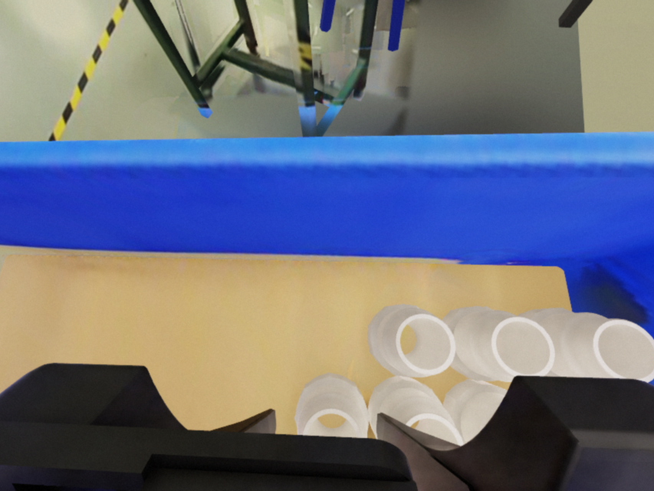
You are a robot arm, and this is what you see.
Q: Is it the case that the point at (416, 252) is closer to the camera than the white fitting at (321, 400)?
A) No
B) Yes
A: A
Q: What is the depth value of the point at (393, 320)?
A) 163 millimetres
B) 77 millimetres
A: A
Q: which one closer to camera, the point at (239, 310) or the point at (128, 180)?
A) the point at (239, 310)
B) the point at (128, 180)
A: B
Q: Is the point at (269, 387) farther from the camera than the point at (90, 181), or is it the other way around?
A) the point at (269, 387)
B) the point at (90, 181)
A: A
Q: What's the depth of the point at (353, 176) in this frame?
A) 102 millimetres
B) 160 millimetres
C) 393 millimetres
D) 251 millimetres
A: A
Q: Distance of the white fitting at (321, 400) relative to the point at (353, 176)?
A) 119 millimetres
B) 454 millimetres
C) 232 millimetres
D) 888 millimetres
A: A
